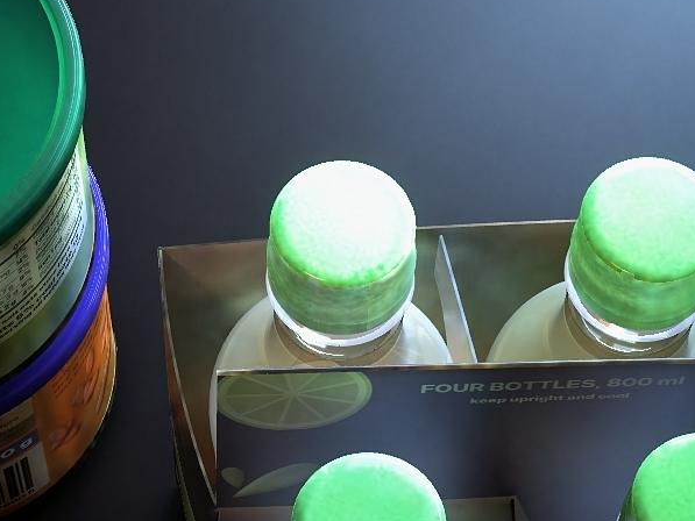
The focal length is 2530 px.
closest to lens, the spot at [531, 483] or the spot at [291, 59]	The spot at [531, 483].
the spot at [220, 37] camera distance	63.9 cm.
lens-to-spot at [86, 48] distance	63.7 cm.
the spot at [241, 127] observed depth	62.7 cm.
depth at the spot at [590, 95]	63.4 cm.
